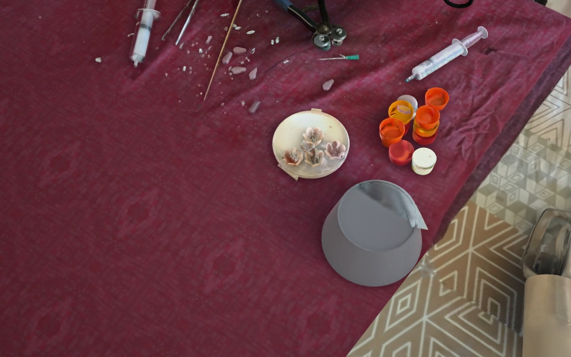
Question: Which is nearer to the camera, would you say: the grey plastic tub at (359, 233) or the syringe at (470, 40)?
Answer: the grey plastic tub

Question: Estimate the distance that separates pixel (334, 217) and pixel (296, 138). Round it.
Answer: about 5 inches

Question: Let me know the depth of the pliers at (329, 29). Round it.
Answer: about 35 inches

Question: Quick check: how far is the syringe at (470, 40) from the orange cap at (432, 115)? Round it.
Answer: about 6 inches

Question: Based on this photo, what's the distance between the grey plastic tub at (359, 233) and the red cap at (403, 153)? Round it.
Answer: about 6 inches

